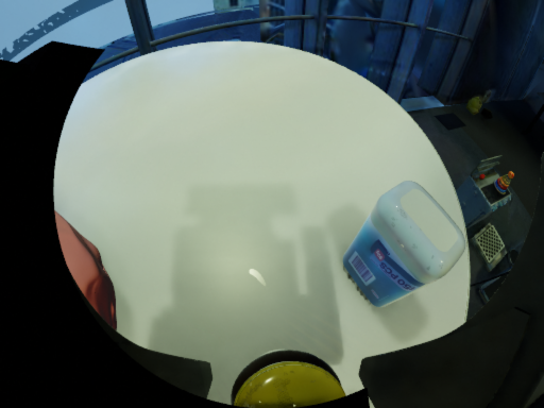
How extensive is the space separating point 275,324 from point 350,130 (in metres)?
0.257

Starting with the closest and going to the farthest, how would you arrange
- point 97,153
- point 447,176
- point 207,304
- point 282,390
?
point 282,390
point 207,304
point 447,176
point 97,153

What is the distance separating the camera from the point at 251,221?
22.6 centimetres

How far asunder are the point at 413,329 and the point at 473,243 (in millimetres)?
1743

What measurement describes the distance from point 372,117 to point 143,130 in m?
0.341

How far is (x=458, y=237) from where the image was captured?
0.107 metres

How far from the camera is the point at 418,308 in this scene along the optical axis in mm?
174

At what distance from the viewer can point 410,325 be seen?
16.6cm

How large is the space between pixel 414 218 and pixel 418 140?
25.2 centimetres

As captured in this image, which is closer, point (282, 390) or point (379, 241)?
point (282, 390)

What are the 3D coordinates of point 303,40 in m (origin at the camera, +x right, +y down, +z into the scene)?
(0.212, -1.104, 1.368)

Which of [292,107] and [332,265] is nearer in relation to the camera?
[332,265]

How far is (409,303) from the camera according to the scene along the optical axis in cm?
17.8

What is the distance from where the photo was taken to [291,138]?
0.960 feet

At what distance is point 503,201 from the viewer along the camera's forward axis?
3.578ft

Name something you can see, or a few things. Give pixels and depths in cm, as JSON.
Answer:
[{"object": "ring stacker", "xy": [504, 180], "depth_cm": 103.4}, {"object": "lattice plate", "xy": [491, 244], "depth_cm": 123.8}]

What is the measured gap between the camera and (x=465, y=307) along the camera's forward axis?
16.8cm

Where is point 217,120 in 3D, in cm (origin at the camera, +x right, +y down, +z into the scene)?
(-7.6, -11.6, 31.6)
